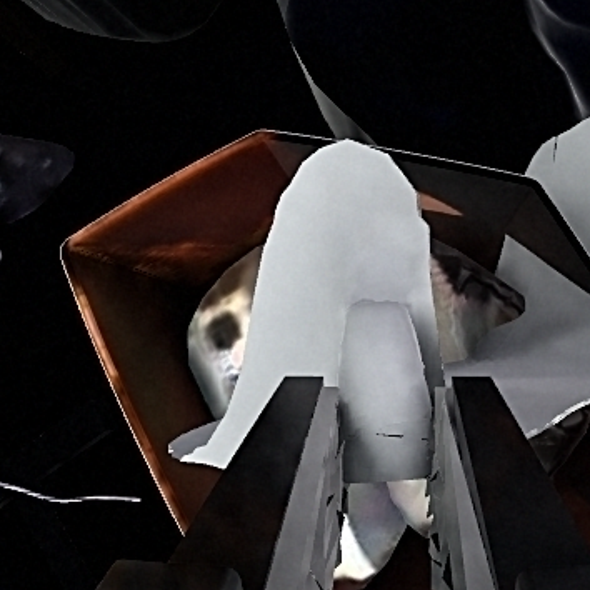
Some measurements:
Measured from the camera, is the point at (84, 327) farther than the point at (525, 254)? yes
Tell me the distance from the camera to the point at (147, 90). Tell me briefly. The scene depth at the point at (147, 90) is 918 mm.
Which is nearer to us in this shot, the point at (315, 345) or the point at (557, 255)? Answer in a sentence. Of the two, the point at (315, 345) and the point at (557, 255), the one nearest the camera is the point at (315, 345).
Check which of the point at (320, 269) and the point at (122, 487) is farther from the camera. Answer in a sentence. Of the point at (320, 269) and the point at (122, 487), the one farther from the camera is the point at (122, 487).
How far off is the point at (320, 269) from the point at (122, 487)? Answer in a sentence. The 3D distance between the point at (122, 487) and the point at (320, 269) comes to 835 mm.
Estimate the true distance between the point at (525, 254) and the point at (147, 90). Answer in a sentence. The estimated distance from the point at (147, 90) to the point at (525, 254) is 747 mm.
